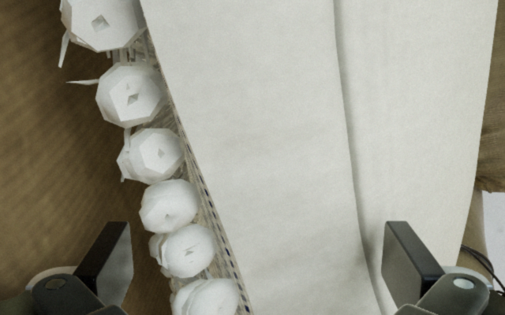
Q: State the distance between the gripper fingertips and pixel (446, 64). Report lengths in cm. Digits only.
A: 9.0
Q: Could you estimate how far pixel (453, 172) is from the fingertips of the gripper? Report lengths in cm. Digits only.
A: 9.8
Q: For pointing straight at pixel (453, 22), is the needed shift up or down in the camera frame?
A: up
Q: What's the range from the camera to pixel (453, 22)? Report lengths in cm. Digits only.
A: 16.5
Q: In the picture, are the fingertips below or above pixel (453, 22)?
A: below
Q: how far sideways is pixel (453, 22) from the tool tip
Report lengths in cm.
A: 6.7 to the right
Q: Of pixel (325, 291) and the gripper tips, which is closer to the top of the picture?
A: the gripper tips
